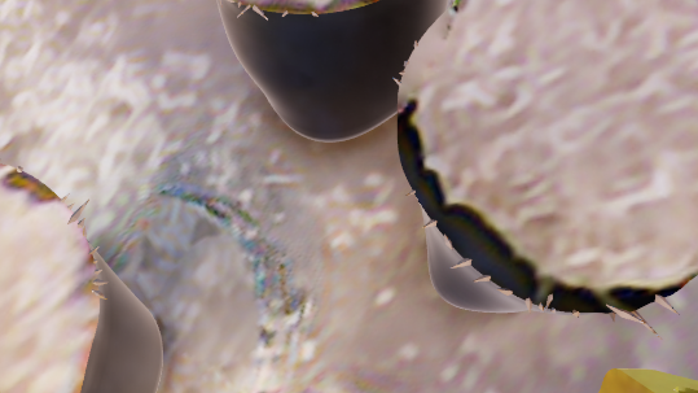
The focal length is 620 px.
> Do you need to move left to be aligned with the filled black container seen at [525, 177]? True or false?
False
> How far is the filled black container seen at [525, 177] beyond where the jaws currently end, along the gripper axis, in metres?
Roughly 0.079 metres
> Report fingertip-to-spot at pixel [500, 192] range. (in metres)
Roughly 0.096 metres
